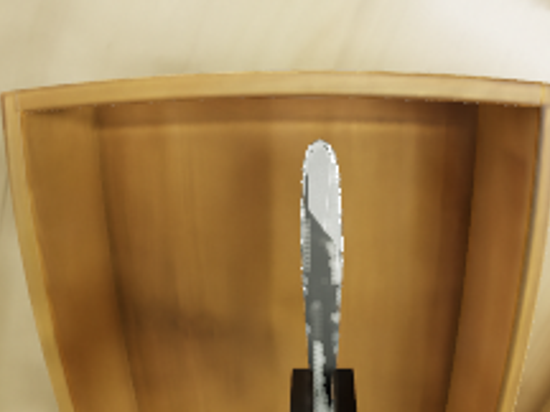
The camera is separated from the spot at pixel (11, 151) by 14 centimetres.
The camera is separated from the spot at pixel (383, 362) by 20 centimetres.
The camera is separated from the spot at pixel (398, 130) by 18 centimetres.
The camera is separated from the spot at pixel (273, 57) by 19 centimetres.
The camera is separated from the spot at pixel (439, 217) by 19 centimetres.
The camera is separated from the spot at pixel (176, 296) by 20 centimetres.
